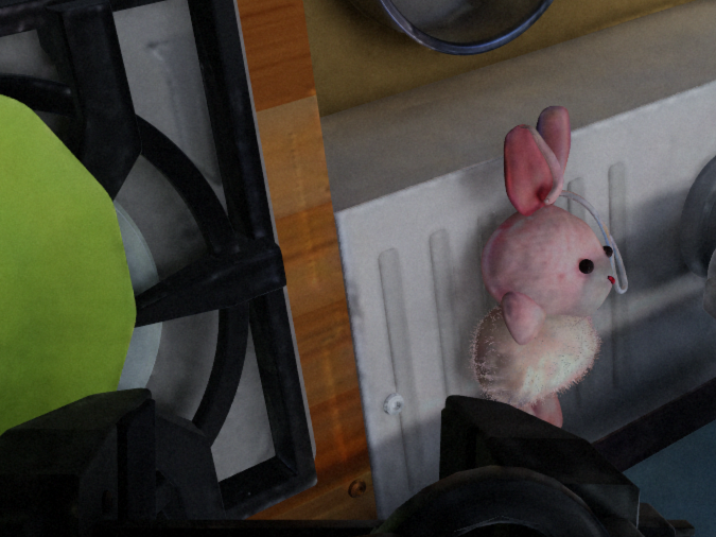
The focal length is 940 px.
At what distance from the camera does the spot at pixel (713, 284) appear?

Around 285 mm.

The pink plush bunny at (511, 344) — depth?

I'd say 275 mm.

camera to the spot at pixel (548, 45) distance pls

406 mm.

What is the depth value of the spot at pixel (318, 426)?

The camera is 273 mm from the spot at pixel (318, 426).

Is the spot at pixel (261, 80) or the spot at pixel (137, 51) the nearer one?

the spot at pixel (137, 51)

depth of the spot at pixel (224, 72)

Around 202 mm.

How far apart are the pink plush bunny at (511, 344) and the spot at pixel (169, 403) in real space, point to point?

My estimate is 102 mm.

